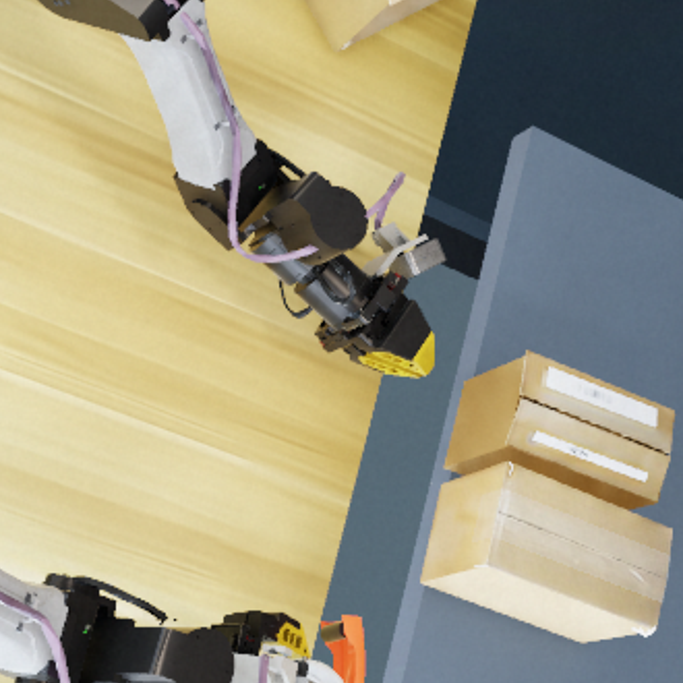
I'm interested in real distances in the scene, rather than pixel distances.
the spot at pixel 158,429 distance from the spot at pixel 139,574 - 14 cm
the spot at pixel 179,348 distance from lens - 164 cm
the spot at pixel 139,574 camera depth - 158 cm
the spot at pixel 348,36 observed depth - 176 cm
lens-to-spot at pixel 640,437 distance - 164 cm
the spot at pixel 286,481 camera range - 166 cm
